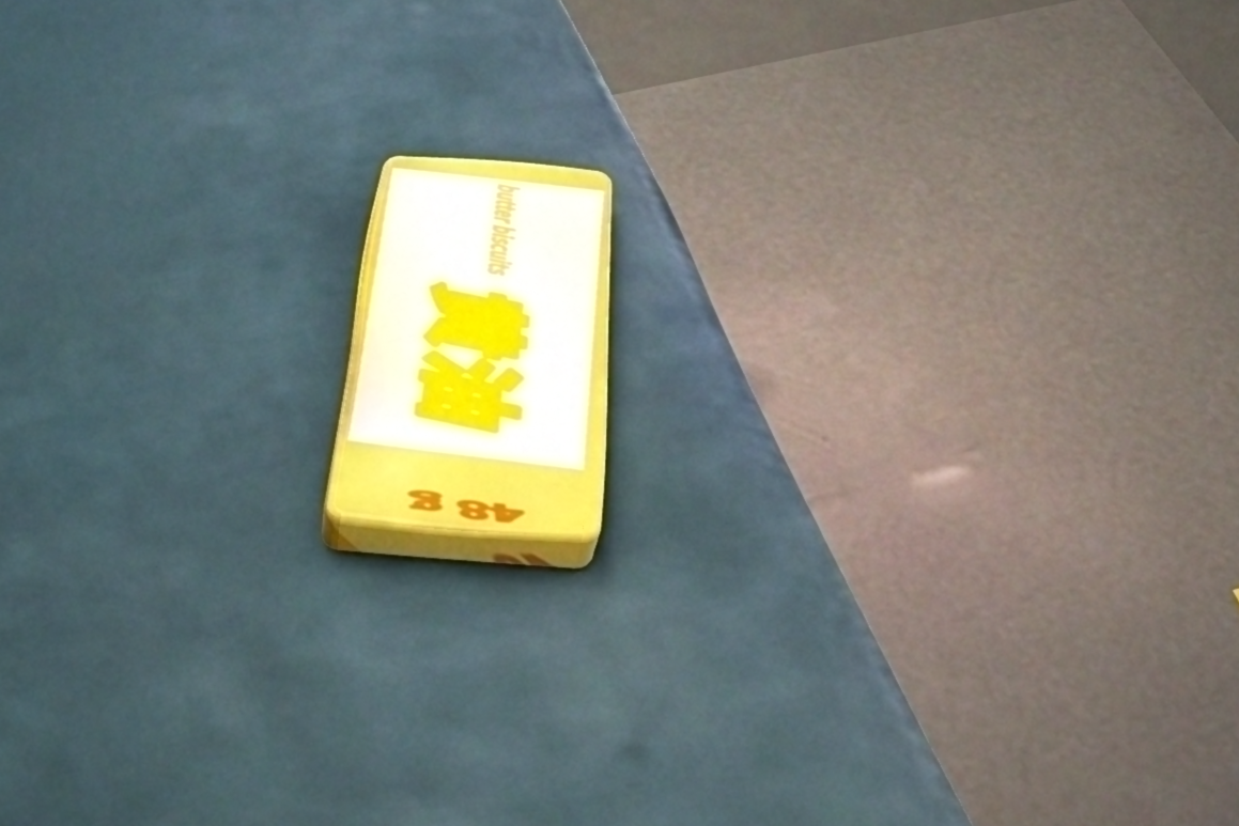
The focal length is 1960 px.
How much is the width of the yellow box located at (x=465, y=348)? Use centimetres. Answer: About 7.7 centimetres across.
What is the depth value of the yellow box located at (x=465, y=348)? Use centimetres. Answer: 59.5 centimetres, roughly.
